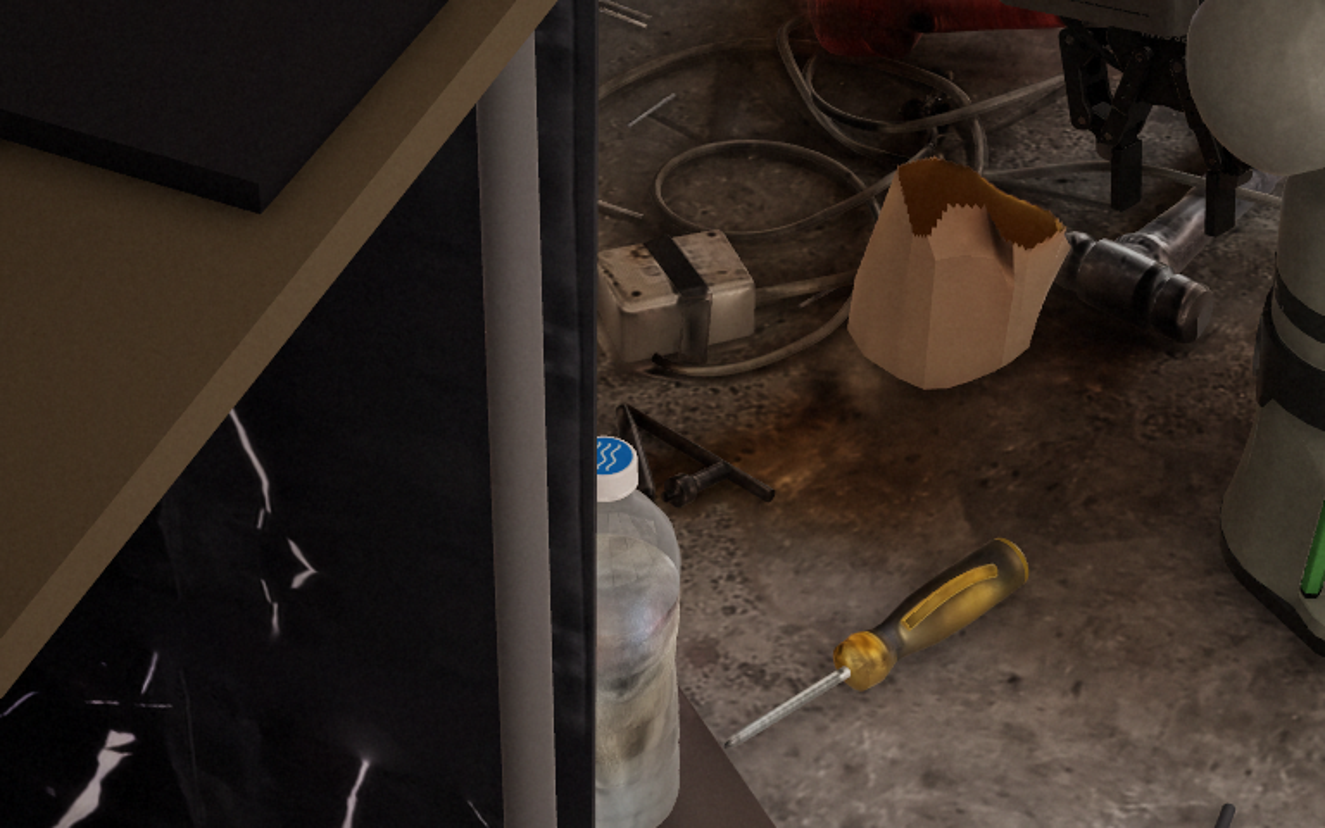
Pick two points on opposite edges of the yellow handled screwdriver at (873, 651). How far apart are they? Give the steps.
Physical size ≈ 2.6 cm
Opposite edges: (860, 631), (888, 673)
Size in the image = √((888 − 860)² + (673 − 631)²) = 50 px
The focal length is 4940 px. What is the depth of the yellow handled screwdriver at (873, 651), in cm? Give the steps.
Distance from the camera = focal length × physical size ÷ size in the image = 4940 × 2.6 ÷ 50 = 256.9 cm
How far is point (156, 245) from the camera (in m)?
1.513
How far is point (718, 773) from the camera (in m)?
2.402
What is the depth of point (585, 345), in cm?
179.6
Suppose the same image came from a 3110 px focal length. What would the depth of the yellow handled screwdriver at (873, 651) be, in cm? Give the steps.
Distance from the camera = focal length × physical size ÷ size in the image = 3110 × 2.6 ÷ 50 = 161.7 cm
